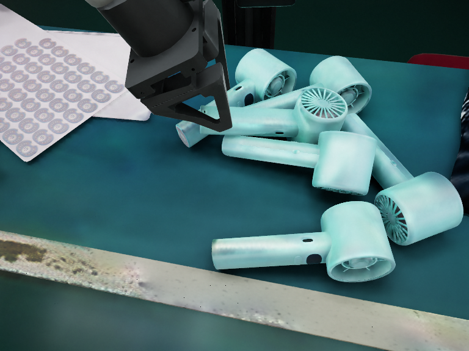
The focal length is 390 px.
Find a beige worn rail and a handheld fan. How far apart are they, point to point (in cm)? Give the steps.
Beige worn rail: at (143, 281), depth ≈ 34.9 cm
Handheld fan: at (364, 235), depth ≈ 31.1 cm
Difference across the image ≈ 19.1 cm
Depth difference = 34.9 - 31.1 = 3.8 cm
Distance = √(difference across the image² + depth difference²) = √(19.1² + 3.8²) = 19.5 cm
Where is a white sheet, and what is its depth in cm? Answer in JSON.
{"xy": [110, 34], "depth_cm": 56.5}
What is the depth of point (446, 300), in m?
0.333
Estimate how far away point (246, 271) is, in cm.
35.4
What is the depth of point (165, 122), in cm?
46.4
